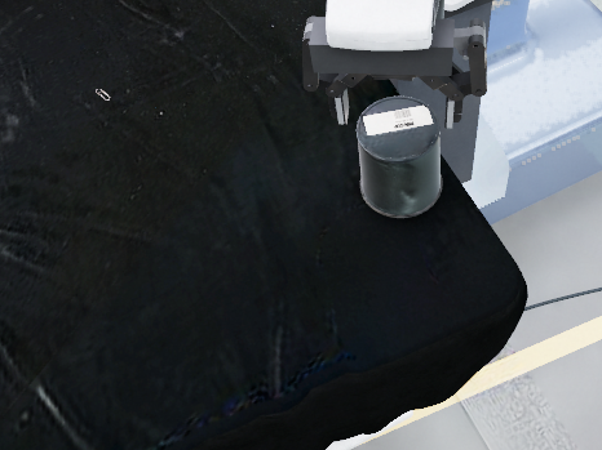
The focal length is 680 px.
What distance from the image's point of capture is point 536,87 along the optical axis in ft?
4.293

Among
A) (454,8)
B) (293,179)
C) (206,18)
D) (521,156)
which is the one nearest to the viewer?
(293,179)

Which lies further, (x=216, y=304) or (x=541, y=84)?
(x=541, y=84)

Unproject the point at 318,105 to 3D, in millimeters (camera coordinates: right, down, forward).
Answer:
(21, -143, 812)

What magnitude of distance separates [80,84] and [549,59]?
0.900 meters

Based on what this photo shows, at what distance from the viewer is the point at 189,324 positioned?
0.683 metres

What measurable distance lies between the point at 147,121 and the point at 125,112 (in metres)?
0.035

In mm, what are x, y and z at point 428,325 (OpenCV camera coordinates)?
(121, 96, 645)

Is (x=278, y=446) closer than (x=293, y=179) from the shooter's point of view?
Yes

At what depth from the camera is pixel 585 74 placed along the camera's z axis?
131.5 centimetres

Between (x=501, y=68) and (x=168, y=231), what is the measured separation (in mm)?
841

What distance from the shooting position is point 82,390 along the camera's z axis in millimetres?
663

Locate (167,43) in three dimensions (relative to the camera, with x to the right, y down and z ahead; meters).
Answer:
(-0.175, -0.239, 0.905)

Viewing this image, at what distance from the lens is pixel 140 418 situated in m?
0.640

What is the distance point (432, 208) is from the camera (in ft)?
2.341

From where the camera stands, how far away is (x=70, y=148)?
83.0cm

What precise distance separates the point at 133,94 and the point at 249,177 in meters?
0.209

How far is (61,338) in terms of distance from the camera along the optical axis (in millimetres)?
696

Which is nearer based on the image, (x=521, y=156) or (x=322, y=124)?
(x=322, y=124)

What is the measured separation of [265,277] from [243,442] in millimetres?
161

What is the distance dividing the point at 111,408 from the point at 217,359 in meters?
0.106

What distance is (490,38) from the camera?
1.263 meters

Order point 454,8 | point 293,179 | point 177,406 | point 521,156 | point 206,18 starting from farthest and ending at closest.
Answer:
point 521,156
point 206,18
point 454,8
point 293,179
point 177,406
